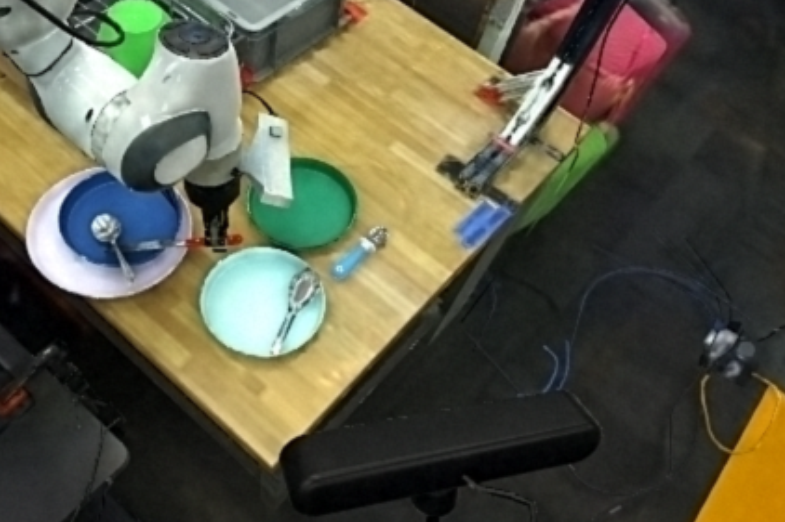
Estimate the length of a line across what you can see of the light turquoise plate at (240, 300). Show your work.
Physical size ≈ 13.0 cm
Opposite edges: (204, 281), (286, 310)
Size in the image = √((286 − 204)² + (310 − 281)²) = 87 px
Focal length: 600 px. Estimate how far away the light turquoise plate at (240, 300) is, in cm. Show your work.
Depth = focal length × physical size / size in the image = 600 × 13.0 / 87 = 89.7 cm
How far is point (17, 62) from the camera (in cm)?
56.0
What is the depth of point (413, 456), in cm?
29.7
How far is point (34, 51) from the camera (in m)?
0.55
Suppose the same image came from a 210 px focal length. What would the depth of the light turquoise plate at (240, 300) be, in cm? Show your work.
Depth = focal length × physical size / size in the image = 210 × 13.0 / 87 = 31.4 cm
